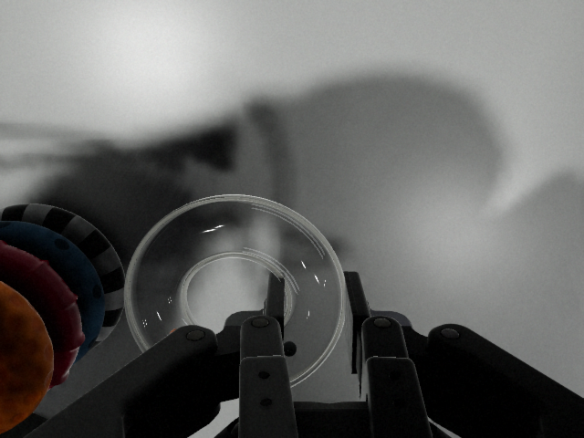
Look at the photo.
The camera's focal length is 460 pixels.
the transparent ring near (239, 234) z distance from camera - 16 cm
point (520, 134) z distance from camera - 29 cm
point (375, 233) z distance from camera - 31 cm
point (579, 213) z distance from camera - 31 cm
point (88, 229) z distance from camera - 28 cm
